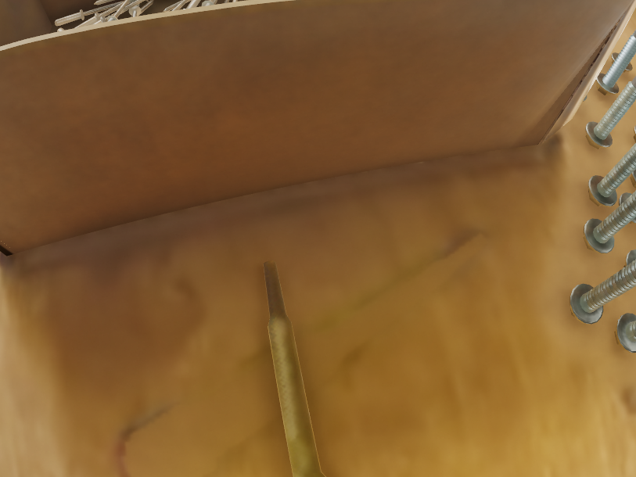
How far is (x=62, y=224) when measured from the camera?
0.404 ft

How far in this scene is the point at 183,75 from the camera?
0.07m

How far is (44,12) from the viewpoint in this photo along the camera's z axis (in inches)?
6.97

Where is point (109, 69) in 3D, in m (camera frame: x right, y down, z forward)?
(-0.035, -0.029, 0.065)

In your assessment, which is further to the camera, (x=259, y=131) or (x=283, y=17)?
(x=259, y=131)

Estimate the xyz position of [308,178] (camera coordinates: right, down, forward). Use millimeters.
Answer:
(-3, -19, 141)

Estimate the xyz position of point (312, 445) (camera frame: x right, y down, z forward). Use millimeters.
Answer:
(-1, 52, 102)

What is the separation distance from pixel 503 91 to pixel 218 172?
0.264ft

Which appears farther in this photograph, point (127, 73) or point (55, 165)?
point (55, 165)

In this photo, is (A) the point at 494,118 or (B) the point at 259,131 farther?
(A) the point at 494,118

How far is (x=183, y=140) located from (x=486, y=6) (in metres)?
0.07

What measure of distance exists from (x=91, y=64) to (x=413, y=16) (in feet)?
0.18

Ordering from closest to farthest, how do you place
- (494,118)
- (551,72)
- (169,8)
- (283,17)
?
1. (283,17)
2. (551,72)
3. (494,118)
4. (169,8)

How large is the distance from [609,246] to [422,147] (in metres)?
0.08

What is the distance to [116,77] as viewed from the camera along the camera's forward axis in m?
0.07

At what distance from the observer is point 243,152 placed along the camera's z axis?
0.11 meters

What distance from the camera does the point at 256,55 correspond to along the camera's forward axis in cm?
6.9

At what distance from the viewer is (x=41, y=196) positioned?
10.4 cm

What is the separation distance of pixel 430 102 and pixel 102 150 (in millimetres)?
79

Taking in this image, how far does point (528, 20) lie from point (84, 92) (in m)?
0.09

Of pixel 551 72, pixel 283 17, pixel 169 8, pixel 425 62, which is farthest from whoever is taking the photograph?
pixel 169 8

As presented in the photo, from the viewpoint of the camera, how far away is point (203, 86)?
75 millimetres

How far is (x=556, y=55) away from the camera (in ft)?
0.31
